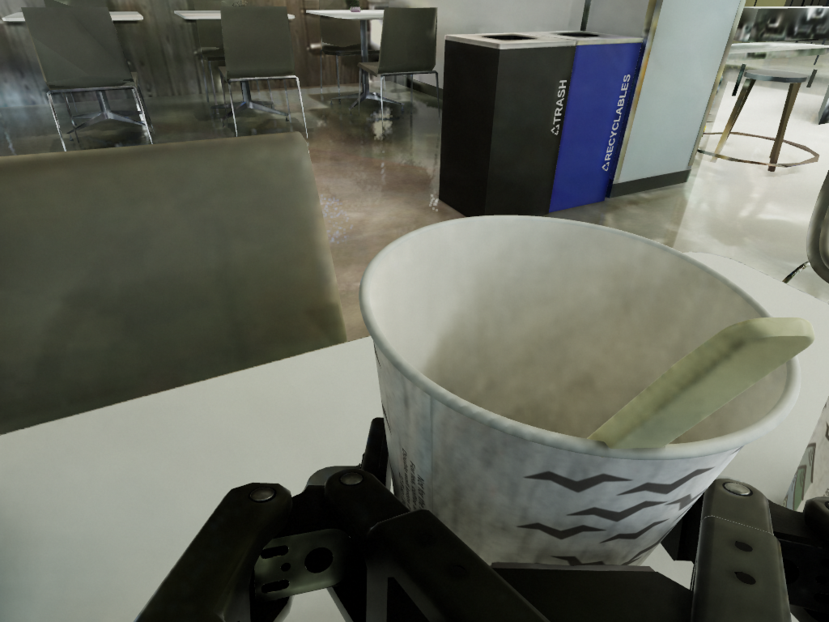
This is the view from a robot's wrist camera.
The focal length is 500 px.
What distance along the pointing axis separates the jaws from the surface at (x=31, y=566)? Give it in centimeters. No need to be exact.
about 4 centimeters
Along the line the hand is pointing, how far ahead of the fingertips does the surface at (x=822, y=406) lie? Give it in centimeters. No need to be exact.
about 14 centimeters
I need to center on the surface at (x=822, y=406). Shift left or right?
right
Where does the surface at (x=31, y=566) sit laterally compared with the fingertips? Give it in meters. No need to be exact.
0.20 meters to the left
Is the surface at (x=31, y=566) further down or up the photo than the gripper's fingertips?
down
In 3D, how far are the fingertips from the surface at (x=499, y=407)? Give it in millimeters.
about 11 millimeters
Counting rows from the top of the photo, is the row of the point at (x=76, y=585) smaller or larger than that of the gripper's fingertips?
larger
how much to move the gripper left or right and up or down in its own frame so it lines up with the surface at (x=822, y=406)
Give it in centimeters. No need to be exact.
23 centimeters to the right / 5 centimeters down
